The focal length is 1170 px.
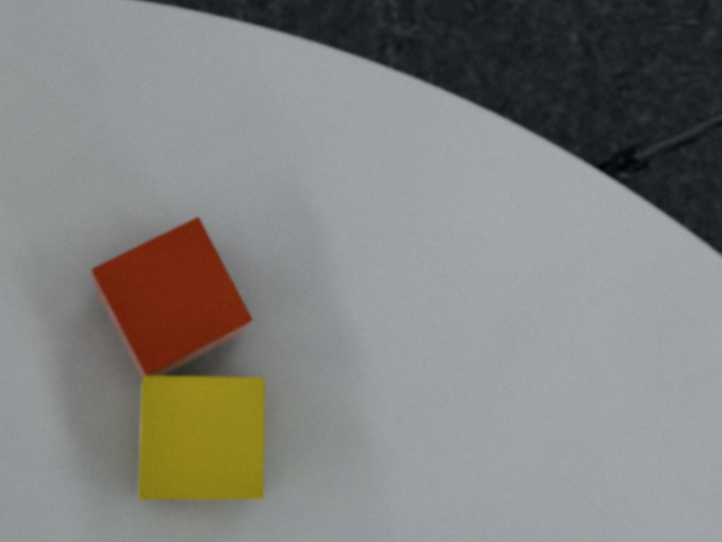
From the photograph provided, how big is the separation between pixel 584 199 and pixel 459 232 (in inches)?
2.66

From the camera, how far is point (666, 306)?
0.579 m

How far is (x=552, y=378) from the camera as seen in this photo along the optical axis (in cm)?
56.1

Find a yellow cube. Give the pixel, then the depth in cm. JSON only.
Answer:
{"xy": [216, 417], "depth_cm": 47.7}

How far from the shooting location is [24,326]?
0.517 meters

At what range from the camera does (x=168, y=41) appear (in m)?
0.552

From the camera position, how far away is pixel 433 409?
54.7cm

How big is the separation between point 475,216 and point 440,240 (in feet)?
0.070

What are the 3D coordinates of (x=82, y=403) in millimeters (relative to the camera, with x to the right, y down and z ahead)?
(-123, 58, 516)

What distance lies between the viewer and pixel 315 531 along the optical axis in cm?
52.7

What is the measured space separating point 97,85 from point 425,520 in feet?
0.825

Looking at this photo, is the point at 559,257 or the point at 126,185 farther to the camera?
the point at 559,257

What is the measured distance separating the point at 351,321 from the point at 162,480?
123mm

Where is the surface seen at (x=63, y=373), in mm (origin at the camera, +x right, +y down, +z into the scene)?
(-131, 45, 517)

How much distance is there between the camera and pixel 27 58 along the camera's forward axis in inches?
21.14

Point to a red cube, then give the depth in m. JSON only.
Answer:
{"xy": [163, 290], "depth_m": 0.482}

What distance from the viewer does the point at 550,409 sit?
558 millimetres

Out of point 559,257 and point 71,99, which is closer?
point 71,99
